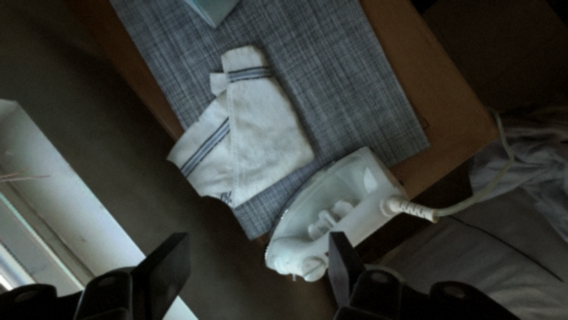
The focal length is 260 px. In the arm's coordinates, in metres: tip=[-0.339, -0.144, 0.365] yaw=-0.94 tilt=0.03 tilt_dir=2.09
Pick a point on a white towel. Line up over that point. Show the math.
White towel: pixel (234, 154)
Spot straight below the gripper: (282, 167)
Error right in the picture ≈ -0.076 m
Error up in the picture ≈ 0.022 m
Picture right, in the arm's axes = (cos(yaw), sin(yaw)) = (cos(-0.94), sin(-0.94)) = (0.590, -0.808)
Picture up, in the arm's axes = (-sin(yaw), cos(yaw)) = (0.808, 0.590)
Move = error right · picture right + error up · picture up = -0.076 · (0.590, -0.808) + 0.022 · (0.808, 0.590) = (-0.027, 0.074) m
Goal = tip + move = (-0.339, -0.144) + (-0.027, 0.074) = (-0.366, -0.070) m
Distance to move = √((-0.027)² + 0.074²) = 0.079 m
Lined up already (within 0.02 m)? 0.079 ≥ 0.02, so no
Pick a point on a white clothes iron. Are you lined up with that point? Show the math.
White clothes iron: pixel (350, 208)
Spot straight below the gripper: (282, 167)
Error right in the picture ≈ 0.096 m
Error up in the picture ≈ -0.048 m
Picture right, in the arm's axes = (cos(yaw), sin(yaw)) = (cos(-0.94), sin(-0.94)) = (0.590, -0.808)
Picture up, in the arm's axes = (-sin(yaw), cos(yaw)) = (0.808, 0.590)
Move = error right · picture right + error up · picture up = 0.096 · (0.590, -0.808) + (-0.048) · (0.808, 0.590) = (0.018, -0.106) m
Goal = tip + move = (-0.339, -0.144) + (0.018, -0.106) = (-0.321, -0.250) m
Distance to move = √(0.018² + (-0.106)²) = 0.108 m
Lined up (within 0.02 m)? 0.108 ≥ 0.02, so no
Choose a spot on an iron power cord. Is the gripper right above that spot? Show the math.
Iron power cord: pixel (444, 212)
Spot straight below the gripper: (282, 167)
Error right in the picture ≈ 0.162 m
Error up in the picture ≈ -0.021 m
Picture right, in the arm's axes = (cos(yaw), sin(yaw)) = (cos(-0.94), sin(-0.94)) = (0.590, -0.808)
Picture up, in the arm's axes = (-sin(yaw), cos(yaw)) = (0.808, 0.590)
Move = error right · picture right + error up · picture up = 0.162 · (0.590, -0.808) + (-0.021) · (0.808, 0.590) = (0.079, -0.143) m
Goal = tip + move = (-0.339, -0.144) + (0.079, -0.143) = (-0.260, -0.287) m
Distance to move = √(0.079² + (-0.143)²) = 0.163 m
Lined up (within 0.02 m)? 0.163 ≥ 0.02, so no
